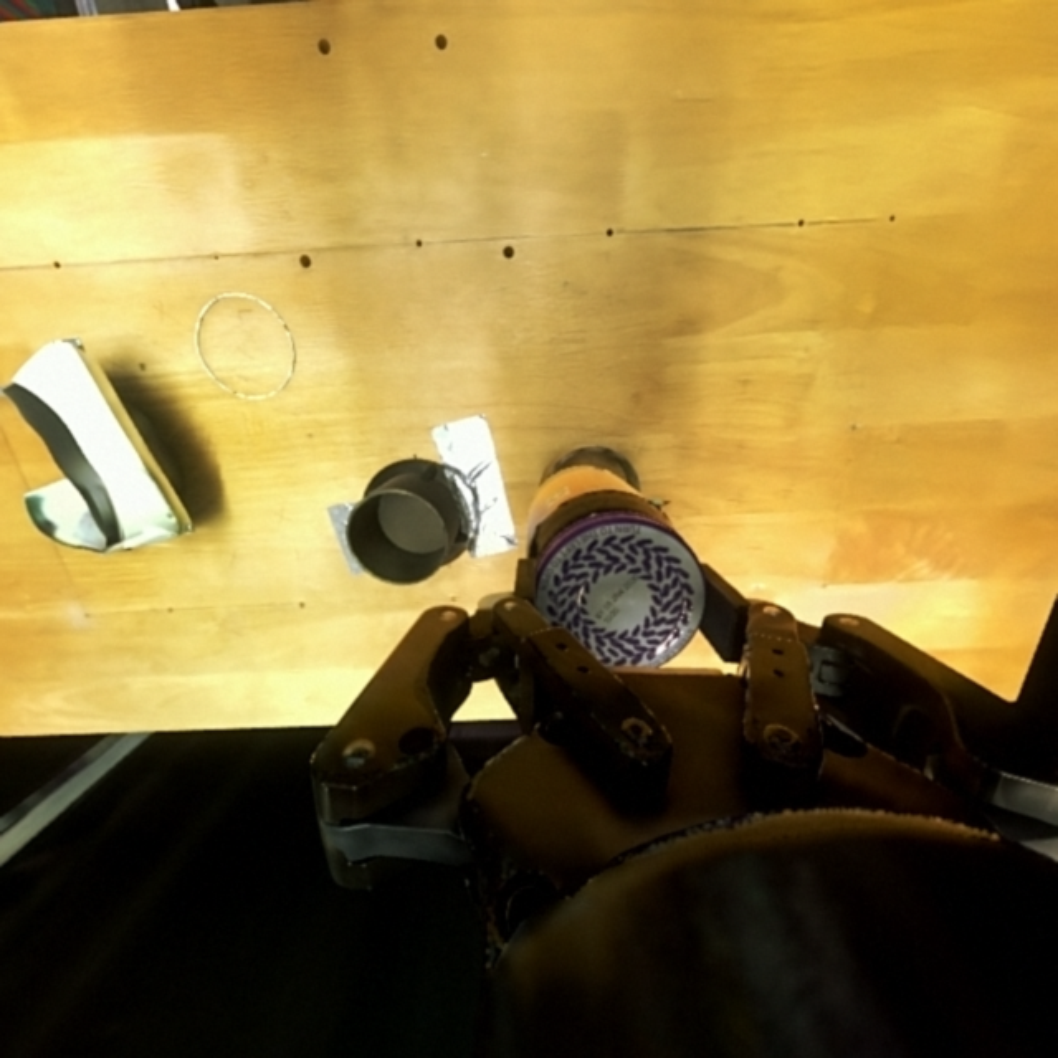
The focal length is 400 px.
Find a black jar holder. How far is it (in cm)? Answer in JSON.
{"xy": [400, 546], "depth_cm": 37.5}
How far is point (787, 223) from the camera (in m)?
0.300
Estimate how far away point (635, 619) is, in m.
0.150
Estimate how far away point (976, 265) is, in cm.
30.7
